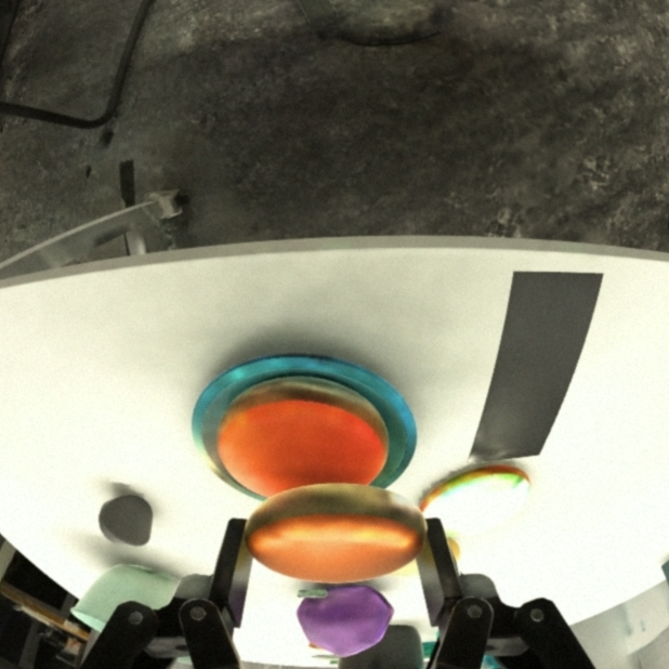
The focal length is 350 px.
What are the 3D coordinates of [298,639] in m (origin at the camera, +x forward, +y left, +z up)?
(0.394, 0.053, -0.461)

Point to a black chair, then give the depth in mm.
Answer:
(24, 110), 397 mm

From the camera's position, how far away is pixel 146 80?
0.667 m

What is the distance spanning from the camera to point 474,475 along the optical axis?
0.167 meters

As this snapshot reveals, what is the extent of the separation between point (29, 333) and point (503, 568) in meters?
0.406

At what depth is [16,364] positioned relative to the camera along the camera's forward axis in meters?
0.144

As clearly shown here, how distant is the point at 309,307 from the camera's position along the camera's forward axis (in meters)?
0.128

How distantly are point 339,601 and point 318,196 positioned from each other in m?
0.833

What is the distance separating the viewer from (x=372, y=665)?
288mm

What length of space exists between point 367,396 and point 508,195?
0.913 meters

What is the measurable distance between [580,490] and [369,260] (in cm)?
23.1

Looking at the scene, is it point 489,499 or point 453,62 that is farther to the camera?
point 453,62

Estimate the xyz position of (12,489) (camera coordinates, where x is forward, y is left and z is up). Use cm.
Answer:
(22.3, 31.9, -15.6)

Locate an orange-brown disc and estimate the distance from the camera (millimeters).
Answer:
[326, 516], 93 millimeters

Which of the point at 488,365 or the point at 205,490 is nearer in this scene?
the point at 488,365

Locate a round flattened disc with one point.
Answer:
(468,515)

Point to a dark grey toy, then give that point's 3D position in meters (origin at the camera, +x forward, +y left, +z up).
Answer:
[119, 524], at (0.173, 0.136, -0.121)

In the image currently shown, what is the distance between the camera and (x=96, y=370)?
144 millimetres

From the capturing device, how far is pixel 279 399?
0.400ft

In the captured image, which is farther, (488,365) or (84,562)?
(84,562)

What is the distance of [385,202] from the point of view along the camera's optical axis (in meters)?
0.851
